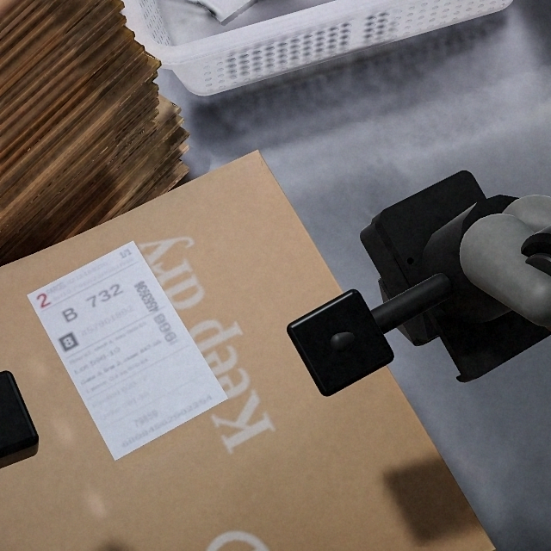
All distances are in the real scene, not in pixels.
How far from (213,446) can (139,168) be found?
392 millimetres

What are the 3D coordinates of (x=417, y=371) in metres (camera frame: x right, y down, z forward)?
(0.116, 0.079, 0.991)

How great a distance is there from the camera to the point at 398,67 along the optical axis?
44.58 inches

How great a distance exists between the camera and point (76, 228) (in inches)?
39.98

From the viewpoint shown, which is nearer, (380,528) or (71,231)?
(380,528)

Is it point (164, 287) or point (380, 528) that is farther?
point (164, 287)

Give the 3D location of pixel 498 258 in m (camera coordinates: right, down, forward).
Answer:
(0.104, -0.008, 0.567)

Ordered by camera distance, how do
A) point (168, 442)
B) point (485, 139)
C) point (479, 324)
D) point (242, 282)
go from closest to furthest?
1. point (479, 324)
2. point (168, 442)
3. point (242, 282)
4. point (485, 139)

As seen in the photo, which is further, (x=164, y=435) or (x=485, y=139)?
(x=485, y=139)

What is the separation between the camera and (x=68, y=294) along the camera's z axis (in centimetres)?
76.7

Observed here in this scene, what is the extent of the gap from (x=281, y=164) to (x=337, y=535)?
1.579 ft

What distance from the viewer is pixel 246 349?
0.739m

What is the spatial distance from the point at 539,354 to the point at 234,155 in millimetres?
325

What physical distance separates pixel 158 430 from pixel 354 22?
499mm

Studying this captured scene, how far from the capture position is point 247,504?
27.19 inches

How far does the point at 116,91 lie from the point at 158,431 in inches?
11.13

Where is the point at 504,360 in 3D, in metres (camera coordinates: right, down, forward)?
(0.122, 0.045, 0.643)

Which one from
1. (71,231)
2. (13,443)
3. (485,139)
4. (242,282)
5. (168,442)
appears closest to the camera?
(13,443)

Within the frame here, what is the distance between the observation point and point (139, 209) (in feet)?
2.608

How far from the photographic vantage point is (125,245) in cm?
78.2

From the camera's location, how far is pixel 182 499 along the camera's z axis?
695mm

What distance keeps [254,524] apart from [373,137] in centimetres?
50.3

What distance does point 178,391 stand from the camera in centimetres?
72.8
